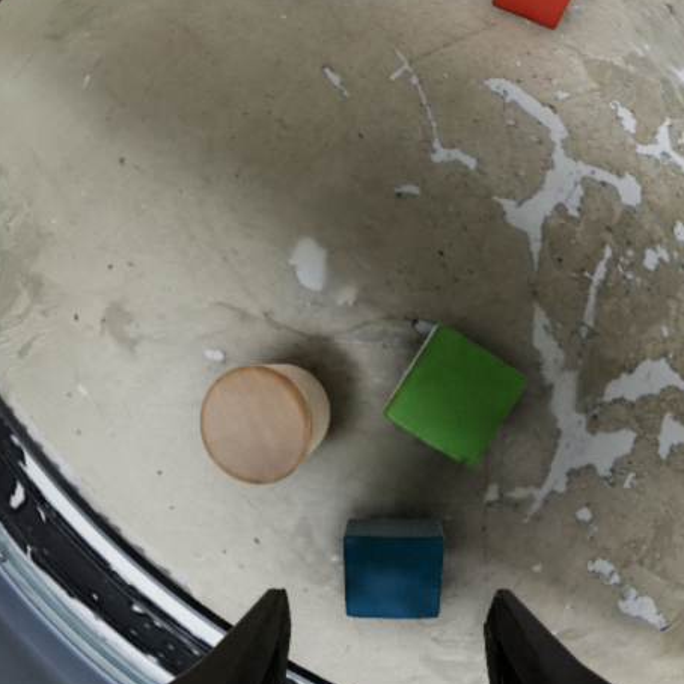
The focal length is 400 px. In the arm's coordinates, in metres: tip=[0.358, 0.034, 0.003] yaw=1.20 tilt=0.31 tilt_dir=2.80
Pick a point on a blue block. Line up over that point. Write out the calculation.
Blue block: pixel (374, 559)
Spot straight below the gripper: (388, 575)
Offset right in the image ≈ -0.003 m
Offset up in the image ≈ 0.006 m
Image right, in the arm's axes = (cos(yaw), sin(yaw)) = (cos(1.20), sin(1.20)) = (0.362, 0.932)
Image up, in the arm's axes = (-sin(yaw), cos(yaw)) = (-0.932, 0.362)
Move = offset right · image right + offset up · image up = -0.003 · (0.362, 0.932) + 0.006 · (-0.932, 0.362) = (-0.007, -0.001) m
Goal = tip + move = (0.358, 0.034) + (-0.007, -0.001) = (0.351, 0.033) m
Length of the move = √((-0.007)² + (-0.001)²) = 0.007 m
Lined up before the move (within 0.02 m)? 0.007 < 0.02, so yes
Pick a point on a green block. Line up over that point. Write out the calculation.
Green block: pixel (451, 386)
Spot straight below the gripper: (388, 575)
Offset right in the image ≈ 0.016 m
Offset up in the image ≈ 0.056 m
Image right, in the arm's axes = (cos(yaw), sin(yaw)) = (cos(1.20), sin(1.20)) = (0.362, 0.932)
Image up, in the arm's axes = (-sin(yaw), cos(yaw)) = (-0.932, 0.362)
Move = offset right · image right + offset up · image up = 0.016 · (0.362, 0.932) + 0.056 · (-0.932, 0.362) = (-0.046, 0.035) m
Goal = tip + move = (0.358, 0.034) + (-0.046, 0.035) = (0.312, 0.069) m
Length of the move = √((-0.046)² + 0.035²) = 0.058 m
Lined up before the move (within 0.02 m)? 0.058 ≥ 0.02, so no
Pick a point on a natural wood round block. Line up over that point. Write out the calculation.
Natural wood round block: pixel (273, 413)
Spot straight below the gripper: (388, 575)
Offset right in the image ≈ -0.027 m
Offset up in the image ≈ 0.051 m
Image right, in the arm's axes = (cos(yaw), sin(yaw)) = (cos(1.20), sin(1.20)) = (0.362, 0.932)
Image up, in the arm's axes = (-sin(yaw), cos(yaw)) = (-0.932, 0.362)
Move = offset right · image right + offset up · image up = -0.027 · (0.362, 0.932) + 0.051 · (-0.932, 0.362) = (-0.057, -0.007) m
Goal = tip + move = (0.358, 0.034) + (-0.057, -0.007) = (0.301, 0.027) m
Length of the move = √((-0.057)² + (-0.007)²) = 0.057 m
Lined up before the move (within 0.02 m)? 0.057 ≥ 0.02, so no
